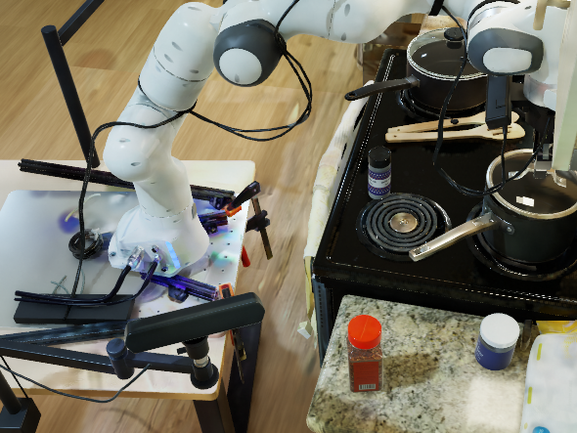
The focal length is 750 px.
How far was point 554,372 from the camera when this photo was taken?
4.059 feet

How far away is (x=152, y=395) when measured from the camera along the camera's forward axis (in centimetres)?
148.1

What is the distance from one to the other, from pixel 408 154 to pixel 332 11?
22.96 inches

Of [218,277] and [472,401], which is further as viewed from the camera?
[218,277]

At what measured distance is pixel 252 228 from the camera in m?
1.88

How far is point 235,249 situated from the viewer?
1.71 meters

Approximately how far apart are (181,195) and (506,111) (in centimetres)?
67.1

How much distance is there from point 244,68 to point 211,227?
650 millimetres

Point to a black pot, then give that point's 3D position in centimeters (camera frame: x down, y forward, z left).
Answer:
(528,238), at (4.0, 134.3, -43.0)

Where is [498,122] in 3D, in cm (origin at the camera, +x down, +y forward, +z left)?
(-14.9, 119.1, -33.4)

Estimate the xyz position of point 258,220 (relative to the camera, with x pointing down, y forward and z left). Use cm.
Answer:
(1.0, 187.7, 7.5)

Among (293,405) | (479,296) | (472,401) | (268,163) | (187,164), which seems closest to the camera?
(472,401)

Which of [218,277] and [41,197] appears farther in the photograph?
[41,197]

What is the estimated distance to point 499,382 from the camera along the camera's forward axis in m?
1.29

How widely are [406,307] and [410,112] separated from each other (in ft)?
1.73

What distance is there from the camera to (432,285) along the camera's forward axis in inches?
54.25

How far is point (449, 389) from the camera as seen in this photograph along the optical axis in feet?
4.24

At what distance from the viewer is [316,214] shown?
1.62 m
